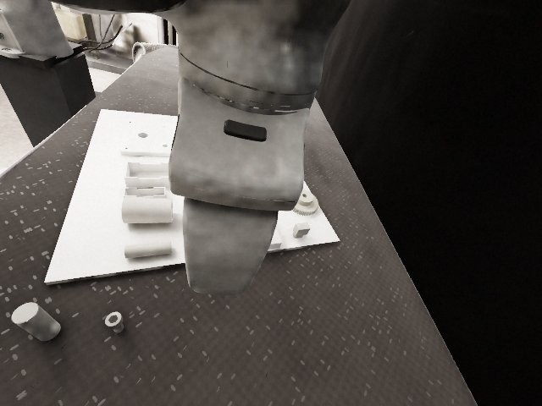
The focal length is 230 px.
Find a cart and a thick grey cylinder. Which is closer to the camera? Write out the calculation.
Cart: pixel (113, 63), depth ≈ 142.7 cm
Thick grey cylinder: pixel (131, 213), depth ≈ 29.0 cm
Compare the depths: 29.0 < 142.7
Closer to the camera: thick grey cylinder
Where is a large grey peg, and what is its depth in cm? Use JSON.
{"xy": [42, 328], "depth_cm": 19.6}
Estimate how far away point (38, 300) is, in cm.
23.1
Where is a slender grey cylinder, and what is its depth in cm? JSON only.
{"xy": [150, 249], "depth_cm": 27.7}
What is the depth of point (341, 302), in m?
0.317
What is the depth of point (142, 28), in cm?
141.6
